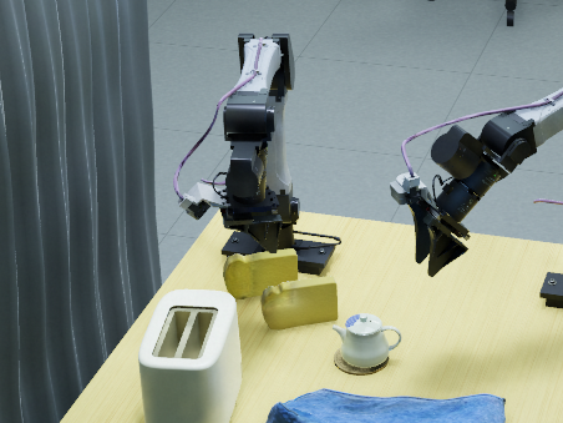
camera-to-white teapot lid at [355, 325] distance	2.98 m
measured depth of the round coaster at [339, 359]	3.02 m
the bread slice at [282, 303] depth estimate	3.09 m
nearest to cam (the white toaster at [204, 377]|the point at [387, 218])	The white toaster at [204, 377]
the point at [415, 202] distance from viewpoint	2.87 m
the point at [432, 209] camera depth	2.82 m
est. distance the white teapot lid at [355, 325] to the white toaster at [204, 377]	0.34 m
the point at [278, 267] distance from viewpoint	3.19 m
